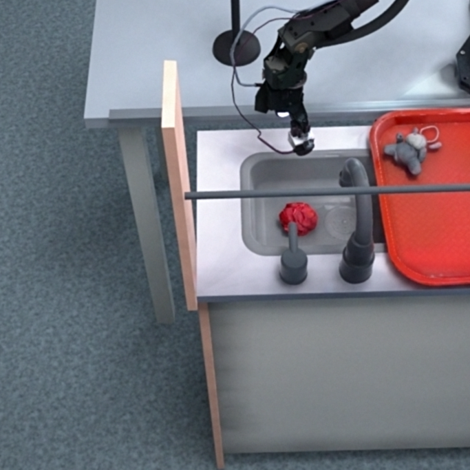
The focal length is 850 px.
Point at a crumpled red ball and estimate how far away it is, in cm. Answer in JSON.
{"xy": [296, 212], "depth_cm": 123.7}
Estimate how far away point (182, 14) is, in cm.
143.4
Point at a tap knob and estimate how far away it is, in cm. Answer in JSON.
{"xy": [290, 274], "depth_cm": 112.1}
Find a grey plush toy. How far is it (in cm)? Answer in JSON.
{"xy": [400, 153], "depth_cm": 122.0}
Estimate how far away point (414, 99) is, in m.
1.31
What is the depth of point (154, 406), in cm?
182.6
